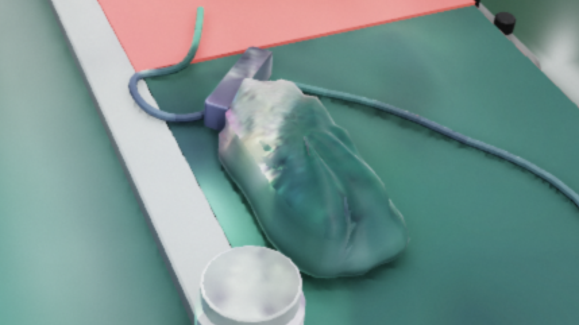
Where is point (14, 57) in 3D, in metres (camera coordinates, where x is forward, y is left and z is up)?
(0.703, 0.204, 0.078)

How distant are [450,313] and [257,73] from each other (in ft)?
0.752

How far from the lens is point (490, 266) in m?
0.550

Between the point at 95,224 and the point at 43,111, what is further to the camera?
the point at 43,111

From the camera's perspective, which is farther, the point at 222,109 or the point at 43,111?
the point at 43,111

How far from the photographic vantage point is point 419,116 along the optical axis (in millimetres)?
643

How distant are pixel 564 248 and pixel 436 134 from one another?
12.9 centimetres

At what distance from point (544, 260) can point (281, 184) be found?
17.1 cm

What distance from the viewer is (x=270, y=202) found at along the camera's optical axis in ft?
1.789

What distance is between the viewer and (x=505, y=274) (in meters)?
0.545

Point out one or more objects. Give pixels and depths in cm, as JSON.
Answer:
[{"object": "translucent green bag", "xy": [327, 190], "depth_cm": 52.0}]

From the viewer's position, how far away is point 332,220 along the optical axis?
0.507m

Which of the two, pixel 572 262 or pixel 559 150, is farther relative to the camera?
pixel 559 150

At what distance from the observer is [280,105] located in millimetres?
591

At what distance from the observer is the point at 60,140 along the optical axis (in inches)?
24.99

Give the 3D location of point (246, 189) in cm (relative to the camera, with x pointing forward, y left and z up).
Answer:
(56.7, 2.6, -1.7)

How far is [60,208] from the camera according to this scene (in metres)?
0.586

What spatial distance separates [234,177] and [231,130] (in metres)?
0.031
